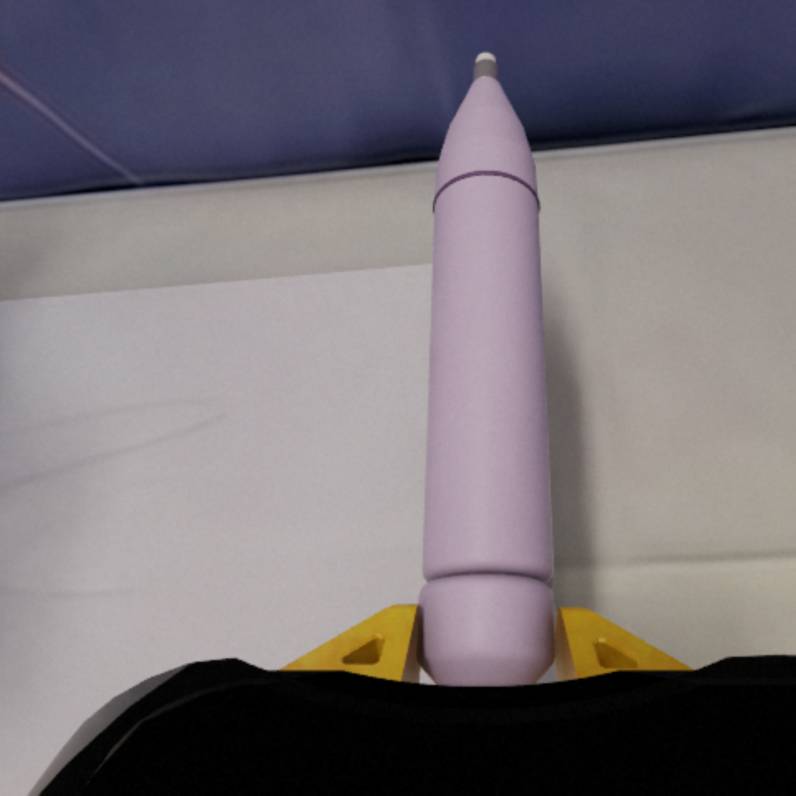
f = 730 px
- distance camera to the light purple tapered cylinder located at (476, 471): 115 millimeters
